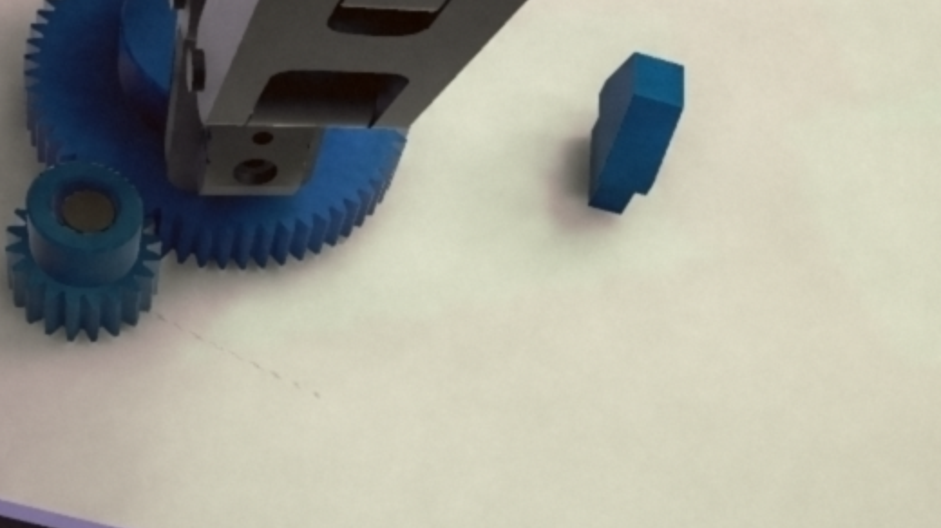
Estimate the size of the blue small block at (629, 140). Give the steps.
Real size ≈ 2.9 cm
Endpoints: (609, 211), (653, 58)
Size in the image = √((653 − 609)² + (211 − 58)²) = 159 px
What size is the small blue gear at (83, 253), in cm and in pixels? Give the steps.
Real size ≈ 2.5 cm
Endpoints: (83, 160), (83, 329)
Size in the image = 329 − 160 = 169 px
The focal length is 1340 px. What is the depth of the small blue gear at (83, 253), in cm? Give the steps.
Distance = focal length × real size / size in the image = 1340 × 2.5 / 169 = 19.8 cm
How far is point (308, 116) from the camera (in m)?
0.155
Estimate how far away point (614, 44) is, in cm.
26.2
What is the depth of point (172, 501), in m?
0.193
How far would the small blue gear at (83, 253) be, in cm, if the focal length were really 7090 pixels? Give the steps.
Distance = focal length × real size / size in the image = 7090 × 2.5 / 169 = 104.9 cm
